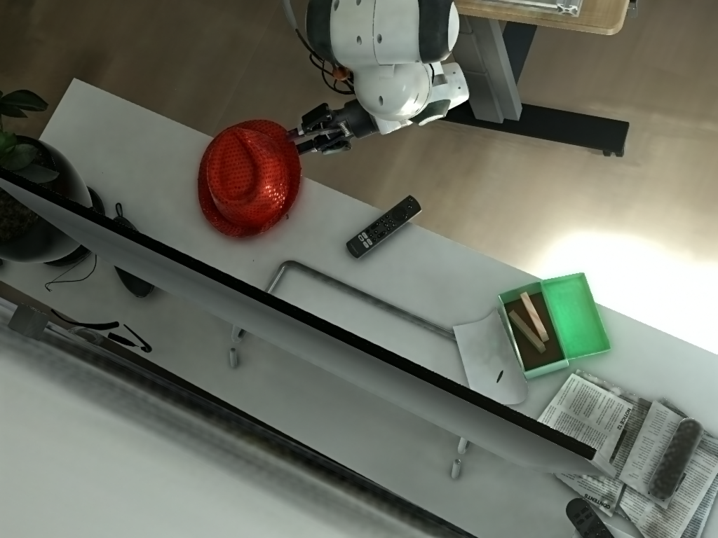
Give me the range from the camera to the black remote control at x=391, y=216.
6.1 feet
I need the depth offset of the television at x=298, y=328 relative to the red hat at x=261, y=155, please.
-2.1 feet
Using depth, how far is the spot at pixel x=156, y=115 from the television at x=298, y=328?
3.2 feet
